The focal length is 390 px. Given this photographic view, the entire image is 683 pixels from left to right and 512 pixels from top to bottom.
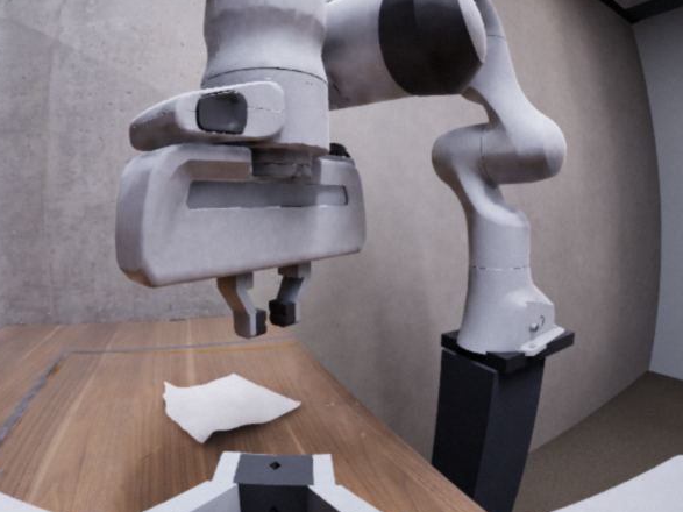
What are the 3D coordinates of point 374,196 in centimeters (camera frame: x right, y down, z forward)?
(9.5, -17.1, 109.4)

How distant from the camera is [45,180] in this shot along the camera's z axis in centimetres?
74.3

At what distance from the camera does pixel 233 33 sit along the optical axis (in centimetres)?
20.1

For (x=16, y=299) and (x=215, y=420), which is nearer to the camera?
(x=215, y=420)

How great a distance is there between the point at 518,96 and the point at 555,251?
112.1cm

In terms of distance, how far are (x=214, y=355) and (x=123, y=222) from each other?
0.545 meters

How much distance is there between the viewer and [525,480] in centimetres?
134.2

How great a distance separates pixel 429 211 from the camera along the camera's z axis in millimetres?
1174

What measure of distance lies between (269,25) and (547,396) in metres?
1.827

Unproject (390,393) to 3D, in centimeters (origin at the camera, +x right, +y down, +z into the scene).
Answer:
(16.0, 43.7, 116.8)

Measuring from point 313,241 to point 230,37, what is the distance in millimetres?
148

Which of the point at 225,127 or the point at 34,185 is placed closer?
the point at 225,127

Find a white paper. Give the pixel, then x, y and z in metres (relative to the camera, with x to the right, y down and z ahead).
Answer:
[197,409], at (-0.187, 0.207, 0.461)

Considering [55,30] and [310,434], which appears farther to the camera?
[55,30]

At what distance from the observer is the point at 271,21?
0.199m

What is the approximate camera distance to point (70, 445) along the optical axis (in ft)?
1.073

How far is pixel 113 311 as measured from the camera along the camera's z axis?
0.838 metres

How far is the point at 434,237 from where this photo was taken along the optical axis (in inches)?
46.75
